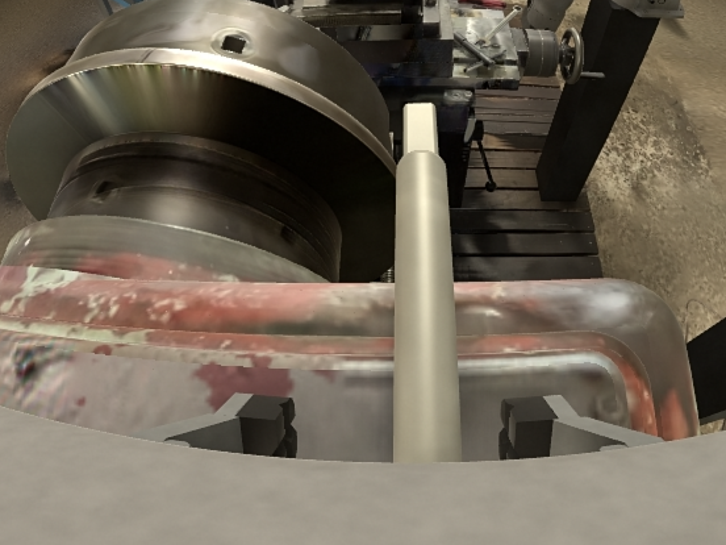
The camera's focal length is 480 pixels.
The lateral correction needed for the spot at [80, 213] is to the left.
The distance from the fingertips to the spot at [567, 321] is 9.2 cm.
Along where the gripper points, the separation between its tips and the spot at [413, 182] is 4.4 cm.
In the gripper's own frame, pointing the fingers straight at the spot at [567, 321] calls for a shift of 6.4 cm to the right and 1.1 cm up.
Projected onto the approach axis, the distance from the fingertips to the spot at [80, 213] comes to 16.8 cm.
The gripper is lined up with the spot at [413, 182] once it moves 0.4 cm to the right and 6.3 cm up.
